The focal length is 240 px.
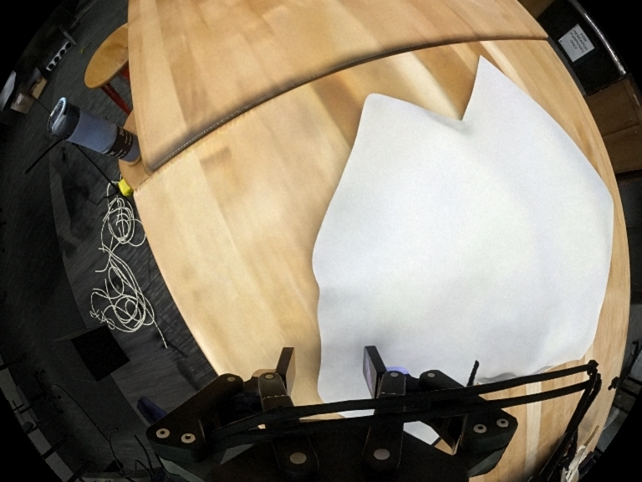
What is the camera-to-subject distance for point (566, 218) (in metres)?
0.160

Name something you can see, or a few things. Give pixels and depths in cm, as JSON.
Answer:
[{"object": "blue flask", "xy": [99, 138], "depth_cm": 32.4}]

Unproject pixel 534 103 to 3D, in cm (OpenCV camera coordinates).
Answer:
(23.1, -14.9, 16.0)

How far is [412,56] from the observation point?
16.4 cm

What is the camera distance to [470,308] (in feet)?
0.527

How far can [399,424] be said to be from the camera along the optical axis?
0.212ft

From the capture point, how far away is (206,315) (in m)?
0.167

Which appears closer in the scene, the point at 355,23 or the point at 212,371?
the point at 355,23

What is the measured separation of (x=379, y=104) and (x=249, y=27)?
0.153 meters

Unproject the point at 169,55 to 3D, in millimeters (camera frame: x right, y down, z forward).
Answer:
(-156, -190, 163)

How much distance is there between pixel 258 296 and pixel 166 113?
0.178 metres

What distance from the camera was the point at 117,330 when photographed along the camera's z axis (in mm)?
1178

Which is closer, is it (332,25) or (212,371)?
(332,25)

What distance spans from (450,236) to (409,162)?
0.061m

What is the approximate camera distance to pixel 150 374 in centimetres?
118.6

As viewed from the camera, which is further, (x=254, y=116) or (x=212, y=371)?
(x=212, y=371)

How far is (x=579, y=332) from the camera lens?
0.533 ft

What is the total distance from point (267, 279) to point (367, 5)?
281mm
